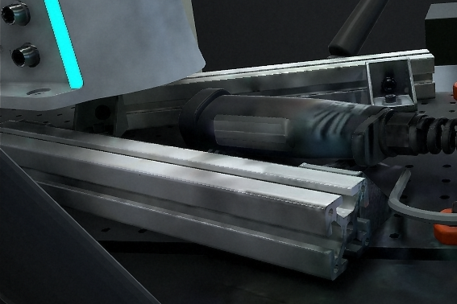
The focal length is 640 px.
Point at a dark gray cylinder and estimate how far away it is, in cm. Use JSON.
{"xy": [213, 124], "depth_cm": 46.5}
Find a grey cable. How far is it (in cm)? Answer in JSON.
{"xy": [446, 219], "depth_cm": 29.6}
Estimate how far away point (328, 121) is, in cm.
41.7
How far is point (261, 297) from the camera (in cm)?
31.9
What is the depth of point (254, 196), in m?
0.327
